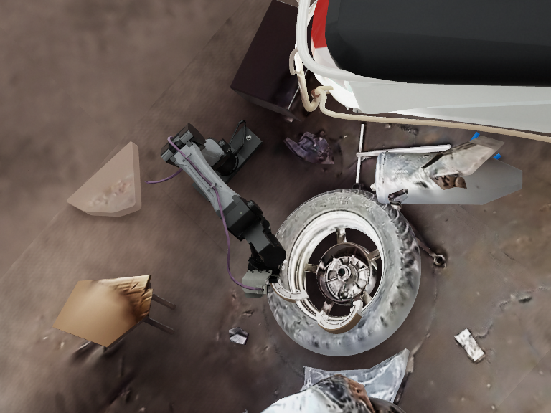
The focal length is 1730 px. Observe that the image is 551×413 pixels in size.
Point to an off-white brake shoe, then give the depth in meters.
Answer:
(303, 295), 4.178 meters

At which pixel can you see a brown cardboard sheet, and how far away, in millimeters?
(107,314), 4295 millimeters

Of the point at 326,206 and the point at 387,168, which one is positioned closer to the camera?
the point at 387,168

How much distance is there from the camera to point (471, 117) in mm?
3552

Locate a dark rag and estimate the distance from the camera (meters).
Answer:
[310, 152], 4.412 meters

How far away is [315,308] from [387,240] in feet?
0.861

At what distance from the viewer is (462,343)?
13.417 feet

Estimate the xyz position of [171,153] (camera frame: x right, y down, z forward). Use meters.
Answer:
(-0.244, -0.125, 4.051)

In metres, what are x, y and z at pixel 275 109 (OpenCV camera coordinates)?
(-0.001, -0.250, 4.456)

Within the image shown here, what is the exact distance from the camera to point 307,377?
420.3 centimetres

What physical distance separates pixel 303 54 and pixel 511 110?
0.436 meters

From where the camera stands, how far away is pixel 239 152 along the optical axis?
448.9 centimetres

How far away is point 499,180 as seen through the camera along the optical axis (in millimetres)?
3771

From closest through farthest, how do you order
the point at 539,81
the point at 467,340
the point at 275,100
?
the point at 539,81 → the point at 467,340 → the point at 275,100

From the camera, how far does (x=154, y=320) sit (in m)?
4.348

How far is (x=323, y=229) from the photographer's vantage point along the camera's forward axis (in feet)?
13.966

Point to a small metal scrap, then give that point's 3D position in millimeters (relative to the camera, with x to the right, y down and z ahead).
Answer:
(242, 337), at (-83, 328, 4338)

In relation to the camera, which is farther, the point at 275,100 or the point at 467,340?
the point at 275,100

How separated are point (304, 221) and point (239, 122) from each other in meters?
0.396

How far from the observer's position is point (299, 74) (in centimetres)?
371.7

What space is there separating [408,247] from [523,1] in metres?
0.906
